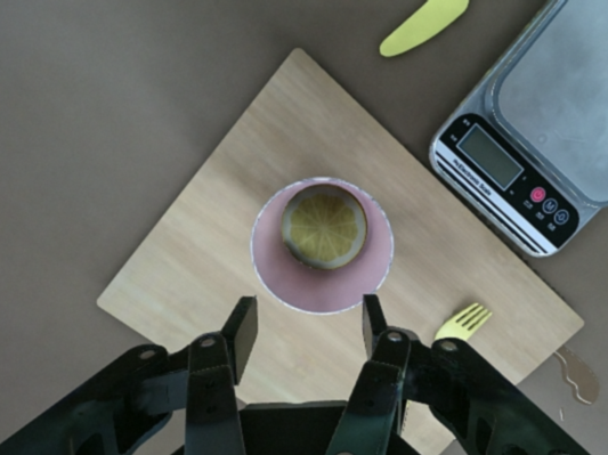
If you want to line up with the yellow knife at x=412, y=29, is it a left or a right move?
right
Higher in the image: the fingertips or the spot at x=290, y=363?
the fingertips
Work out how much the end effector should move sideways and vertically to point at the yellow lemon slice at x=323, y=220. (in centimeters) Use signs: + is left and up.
-0.5, 3.8
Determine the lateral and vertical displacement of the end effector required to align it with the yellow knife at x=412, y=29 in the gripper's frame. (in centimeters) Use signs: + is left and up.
-7.1, 16.9
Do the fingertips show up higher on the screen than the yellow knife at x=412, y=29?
no
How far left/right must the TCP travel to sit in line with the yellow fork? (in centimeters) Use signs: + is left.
-11.2
